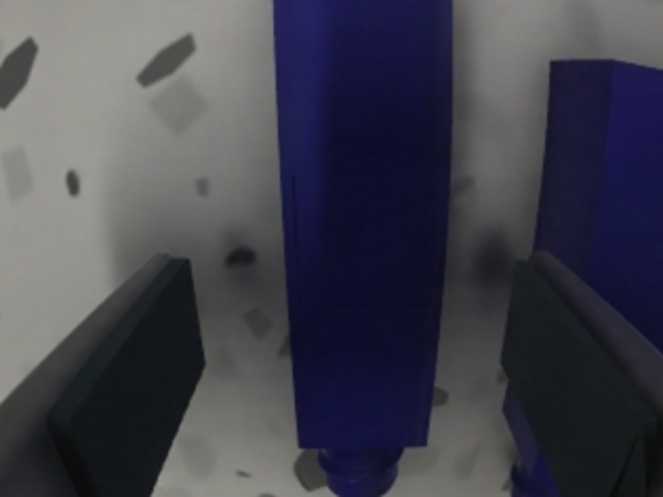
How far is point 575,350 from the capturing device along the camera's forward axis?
0.176 feet

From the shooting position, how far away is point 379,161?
0.082m

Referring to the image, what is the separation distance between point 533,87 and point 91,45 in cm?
10.7

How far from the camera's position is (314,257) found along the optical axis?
0.089m

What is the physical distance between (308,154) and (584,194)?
0.183 ft

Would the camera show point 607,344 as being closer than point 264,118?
Yes

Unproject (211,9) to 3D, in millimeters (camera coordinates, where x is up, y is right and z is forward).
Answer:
(55, -27, 100)

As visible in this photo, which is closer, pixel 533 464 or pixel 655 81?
pixel 655 81

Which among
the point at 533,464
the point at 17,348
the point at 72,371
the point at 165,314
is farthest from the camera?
the point at 17,348

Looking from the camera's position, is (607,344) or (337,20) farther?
(337,20)

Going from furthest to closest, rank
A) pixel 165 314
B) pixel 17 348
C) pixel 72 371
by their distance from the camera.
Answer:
pixel 17 348 → pixel 165 314 → pixel 72 371

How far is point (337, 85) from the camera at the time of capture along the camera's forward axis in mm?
78

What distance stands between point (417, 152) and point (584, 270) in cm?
4.2

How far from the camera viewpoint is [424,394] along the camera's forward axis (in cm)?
9.9

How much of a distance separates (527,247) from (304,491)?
0.350 ft

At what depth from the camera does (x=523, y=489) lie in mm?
122

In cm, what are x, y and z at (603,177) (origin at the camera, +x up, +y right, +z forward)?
(1.4, 5.1, 8.2)

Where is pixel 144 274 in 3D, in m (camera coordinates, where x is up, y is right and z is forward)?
(-0.004, -0.028, 0.070)

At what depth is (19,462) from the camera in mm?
34

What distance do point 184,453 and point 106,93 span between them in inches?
4.46

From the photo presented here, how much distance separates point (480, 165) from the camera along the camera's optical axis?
0.366ft

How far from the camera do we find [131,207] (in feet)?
0.384

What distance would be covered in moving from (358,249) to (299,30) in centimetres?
4.0
